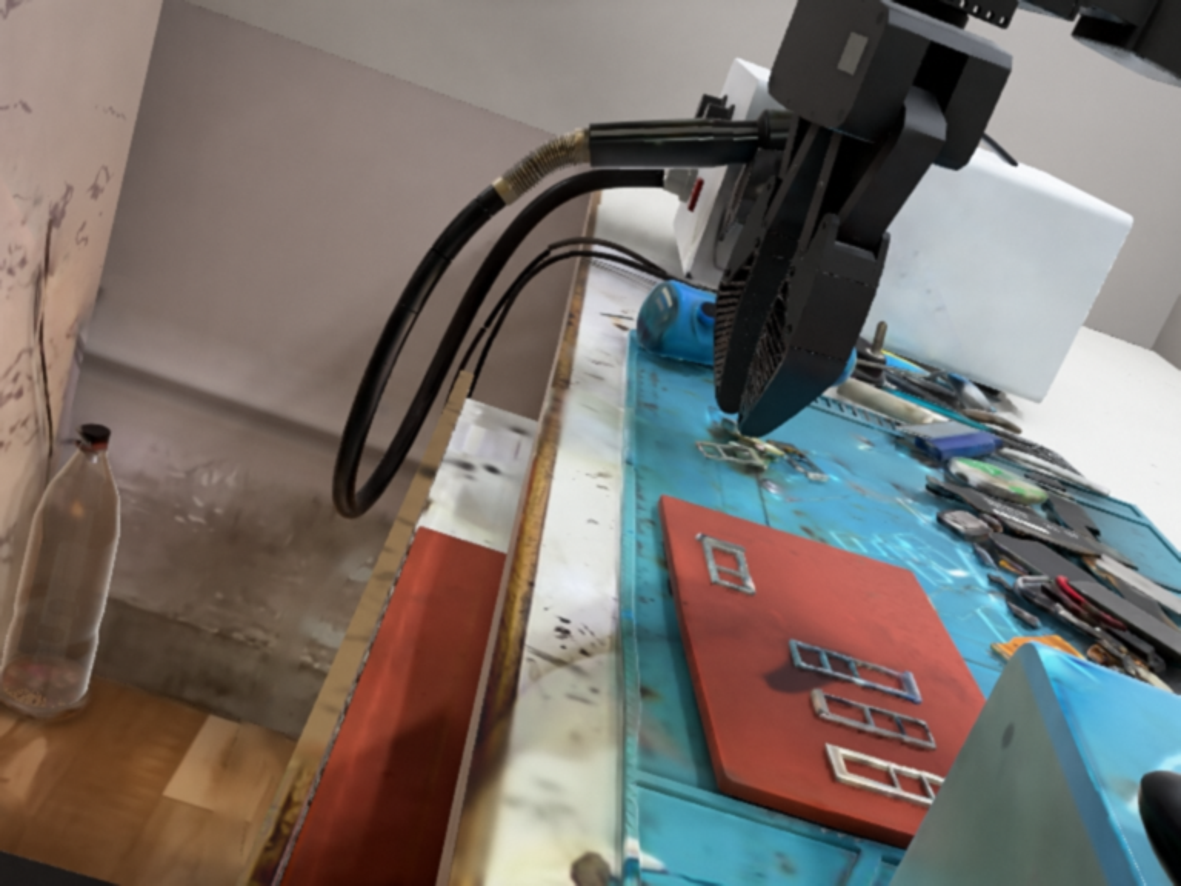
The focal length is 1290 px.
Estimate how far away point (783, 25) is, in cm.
125.1
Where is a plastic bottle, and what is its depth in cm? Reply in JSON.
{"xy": [60, 685], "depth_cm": 141.5}
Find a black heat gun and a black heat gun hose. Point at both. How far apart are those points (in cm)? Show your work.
Black heat gun: at (675, 140), depth ~ 74.2 cm
Black heat gun hose: at (420, 282), depth ~ 76.7 cm
Offset in the image plane ~ 16.9 cm
Depth offset = 76.7 - 74.2 = 2.5 cm
Distance = sqrt(offset in the image plane**2 + depth offset**2) = sqrt(16.9**2 + 2.5**2) = 17.1 cm
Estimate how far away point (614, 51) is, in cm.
126.3
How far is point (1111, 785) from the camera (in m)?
0.19
